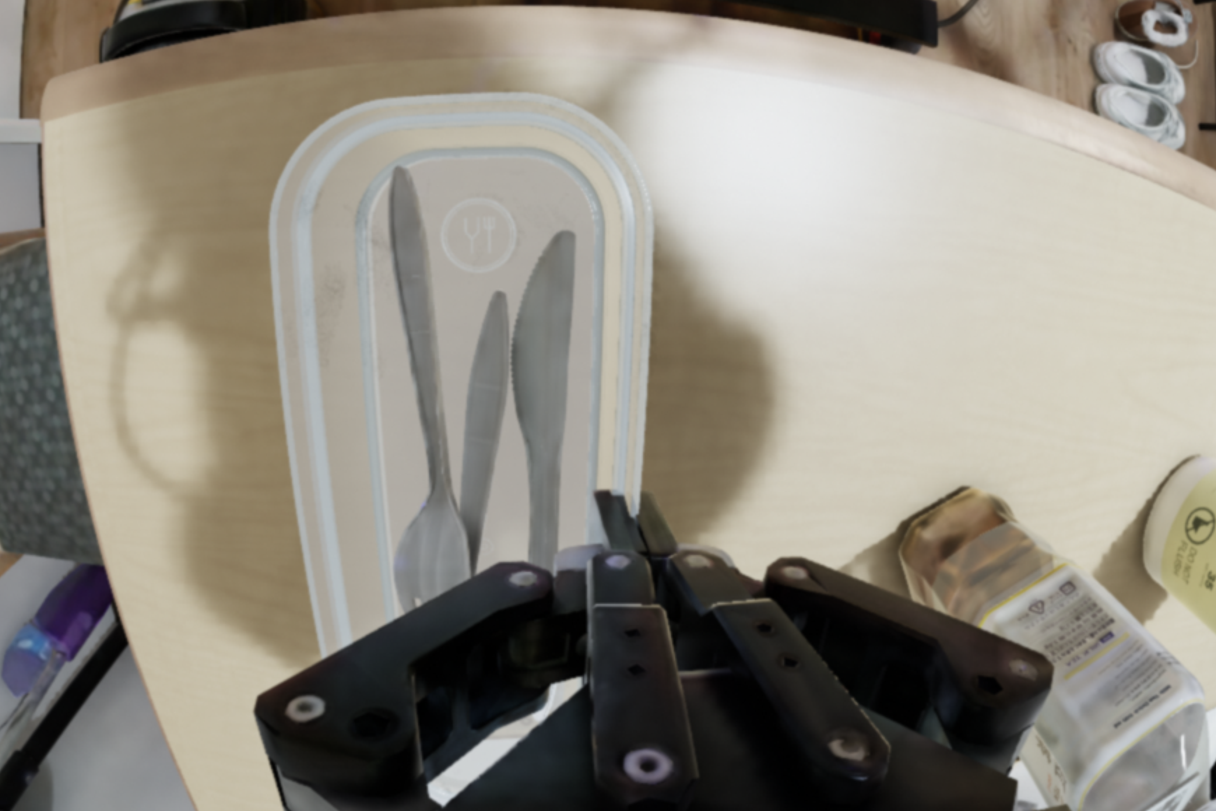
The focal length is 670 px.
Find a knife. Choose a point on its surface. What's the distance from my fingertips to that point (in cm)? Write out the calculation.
Where the fingertips would meet: at (618, 527), depth ≈ 17.0 cm
Knife: at (536, 311), depth ≈ 17.5 cm
Forward = object depth - fingertip depth = 17.5 - 17.0 = 0.5 cm
Right of the fingertips ≈ -2.1 cm
Down from the fingertips ≈ -5.7 cm
Total distance = √(forward² + right² + down²) = √(0.5² + (-2.1)² + (-5.7)²) = 6.1 cm
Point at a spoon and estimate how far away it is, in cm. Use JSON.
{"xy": [482, 455], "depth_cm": 18.8}
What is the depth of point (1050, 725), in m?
0.16
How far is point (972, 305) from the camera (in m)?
0.24
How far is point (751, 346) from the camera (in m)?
0.26
